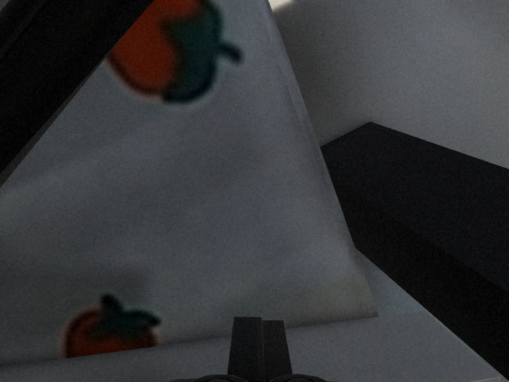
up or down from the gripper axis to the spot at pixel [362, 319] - down
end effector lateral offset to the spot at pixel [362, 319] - right: 38 millimetres
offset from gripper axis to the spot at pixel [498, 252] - right: 209 millimetres, then down: 47 millimetres
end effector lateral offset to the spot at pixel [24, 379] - left: 70 millimetres
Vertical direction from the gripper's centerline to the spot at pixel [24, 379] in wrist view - down
